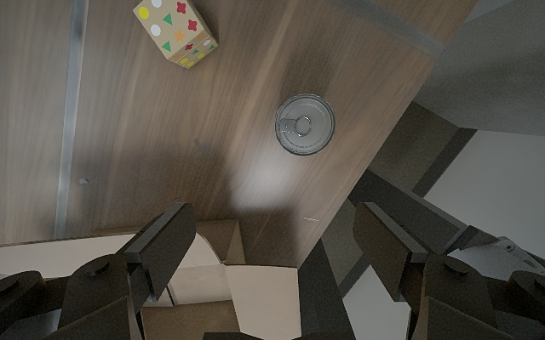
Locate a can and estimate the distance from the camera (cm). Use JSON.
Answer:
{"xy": [305, 127], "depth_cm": 20.2}

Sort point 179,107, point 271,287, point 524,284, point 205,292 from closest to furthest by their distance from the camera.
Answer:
point 524,284 → point 271,287 → point 179,107 → point 205,292

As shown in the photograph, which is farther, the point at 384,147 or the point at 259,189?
the point at 384,147

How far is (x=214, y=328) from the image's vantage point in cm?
36.3

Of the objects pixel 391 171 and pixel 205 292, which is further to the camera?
pixel 391 171

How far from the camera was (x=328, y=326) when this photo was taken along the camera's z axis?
615mm

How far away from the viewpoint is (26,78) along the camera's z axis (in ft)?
0.92

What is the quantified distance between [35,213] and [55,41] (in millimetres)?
319

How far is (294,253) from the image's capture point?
37.5 cm

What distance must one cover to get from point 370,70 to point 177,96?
11.44 inches

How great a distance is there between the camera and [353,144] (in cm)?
30.4

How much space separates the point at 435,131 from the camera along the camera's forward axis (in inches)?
44.90

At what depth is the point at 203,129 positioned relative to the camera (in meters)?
0.30

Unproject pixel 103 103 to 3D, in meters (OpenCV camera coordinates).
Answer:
(-0.265, -0.105, 0.290)

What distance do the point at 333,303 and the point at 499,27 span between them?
94.1cm

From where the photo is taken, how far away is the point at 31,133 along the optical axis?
12.10 inches

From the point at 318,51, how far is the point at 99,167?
0.41m

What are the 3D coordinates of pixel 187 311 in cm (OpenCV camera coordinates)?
(-18.2, 30.4, 39.7)

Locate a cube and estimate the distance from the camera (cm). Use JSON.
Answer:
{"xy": [175, 25], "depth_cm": 20.8}
